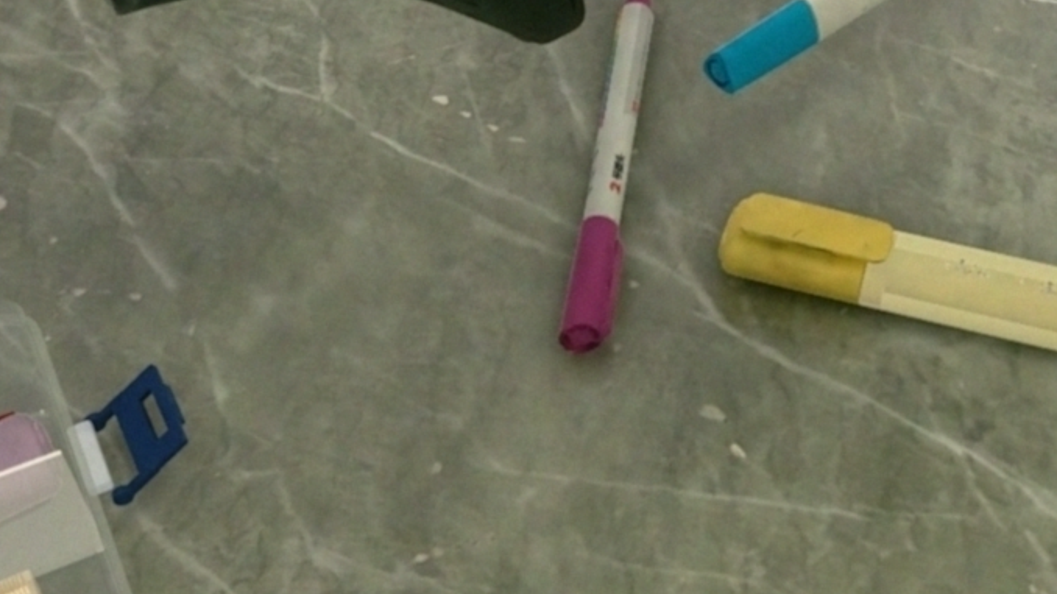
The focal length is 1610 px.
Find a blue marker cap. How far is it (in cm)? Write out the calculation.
Position in the image: (789, 21)
Edge pixels: (710, 81), (813, 17)
Apparent span = sqrt((813 - 710)^2 + (81 - 17)^2) = 121 px
Physical span: about 3.2 cm
Depth = focal length * physical span / apparent span = 1610 * 3.2 / 121 = 42.6 cm
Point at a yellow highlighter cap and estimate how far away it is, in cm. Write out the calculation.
Position in the image: (839, 258)
Edge pixels: (795, 289), (815, 206)
Apparent span = sqrt((815 - 795)^2 + (289 - 206)^2) = 85 px
Physical span: about 2.3 cm
Depth = focal length * physical span / apparent span = 1610 * 2.3 / 85 = 43.6 cm
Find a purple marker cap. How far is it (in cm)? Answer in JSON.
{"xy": [604, 240], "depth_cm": 43.9}
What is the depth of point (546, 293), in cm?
44.2
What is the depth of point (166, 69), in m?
0.503
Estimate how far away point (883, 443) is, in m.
0.409
